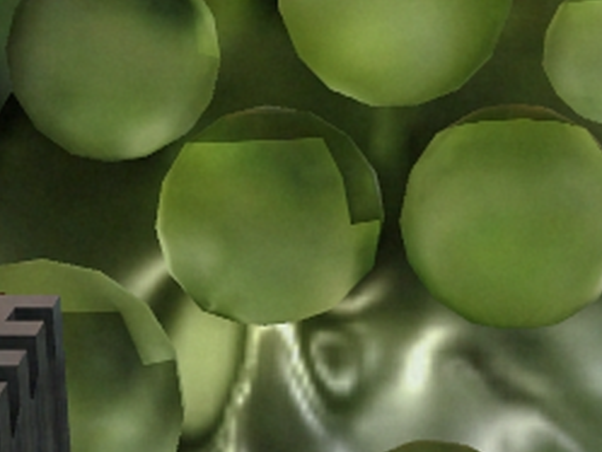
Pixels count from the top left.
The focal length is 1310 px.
Check: the spot at [155, 54] nearer than 8 centimetres to camera?
=> no
Can you tell how far the spot at [139, 264] is from the camera? Round it.
=> 15 centimetres
how far away is the spot at [51, 211] from the camera in this shot
Round it.
=> 15 centimetres
How far into the scene is the spot at [42, 167], counting from the camera? Round it.
=> 16 centimetres
Quick one: depth of the spot at [404, 310]? Round it.
=> 14 centimetres
how about the spot at [252, 332], is it farther than 6 centimetres from the camera
=> yes
Please verify whether the lens is less than 28 centimetres from the spot at [255, 112].
=> yes
